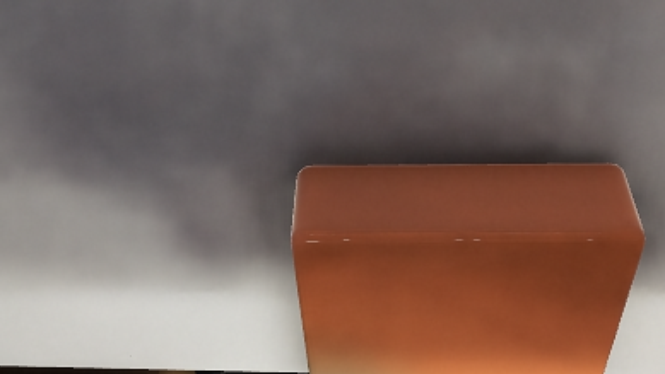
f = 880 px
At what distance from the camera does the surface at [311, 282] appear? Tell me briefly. Approximately 105 mm.
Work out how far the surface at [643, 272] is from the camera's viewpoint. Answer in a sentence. The depth is 120 mm.
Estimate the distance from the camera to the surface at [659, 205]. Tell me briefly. Estimated at 111 mm.
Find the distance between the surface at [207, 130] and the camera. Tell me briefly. Somewhere near 106 mm.
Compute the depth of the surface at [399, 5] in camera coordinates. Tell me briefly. Roughly 93 mm from the viewpoint.
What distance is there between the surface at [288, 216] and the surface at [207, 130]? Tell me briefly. Close to 17 mm.
